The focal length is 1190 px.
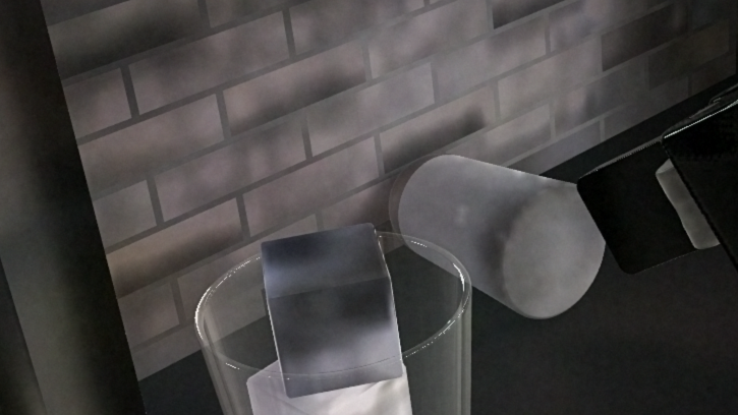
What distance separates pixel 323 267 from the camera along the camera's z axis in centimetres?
19.8

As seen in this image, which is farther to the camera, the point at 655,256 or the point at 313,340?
the point at 655,256

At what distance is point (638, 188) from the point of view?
220 mm

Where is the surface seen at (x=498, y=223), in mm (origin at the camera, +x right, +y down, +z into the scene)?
(31, 4, 283)

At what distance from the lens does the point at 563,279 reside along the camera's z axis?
0.962 feet

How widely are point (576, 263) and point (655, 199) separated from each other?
0.256 ft

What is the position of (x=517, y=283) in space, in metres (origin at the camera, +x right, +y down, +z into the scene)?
(0.036, 0.018, 0.285)

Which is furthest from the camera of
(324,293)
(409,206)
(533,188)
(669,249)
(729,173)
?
(409,206)

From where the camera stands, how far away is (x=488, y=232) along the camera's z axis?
0.285m

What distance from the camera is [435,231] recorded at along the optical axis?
30.3 centimetres

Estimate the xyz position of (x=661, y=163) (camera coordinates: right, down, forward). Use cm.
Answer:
(5.3, -0.8, 21.4)

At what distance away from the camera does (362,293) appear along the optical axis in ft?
0.633

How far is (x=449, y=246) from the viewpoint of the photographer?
29.9 centimetres

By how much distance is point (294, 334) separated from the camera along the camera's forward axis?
7.65 inches

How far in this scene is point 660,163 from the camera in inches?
8.42

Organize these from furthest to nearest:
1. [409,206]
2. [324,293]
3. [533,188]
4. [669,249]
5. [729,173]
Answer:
1. [409,206]
2. [533,188]
3. [669,249]
4. [324,293]
5. [729,173]

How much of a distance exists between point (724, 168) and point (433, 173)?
146 mm

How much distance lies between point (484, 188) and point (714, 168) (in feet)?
0.408

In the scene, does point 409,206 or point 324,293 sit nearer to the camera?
point 324,293

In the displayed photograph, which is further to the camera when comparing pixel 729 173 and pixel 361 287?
pixel 361 287

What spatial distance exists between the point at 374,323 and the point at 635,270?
0.199ft

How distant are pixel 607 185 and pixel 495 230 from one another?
6.0 centimetres
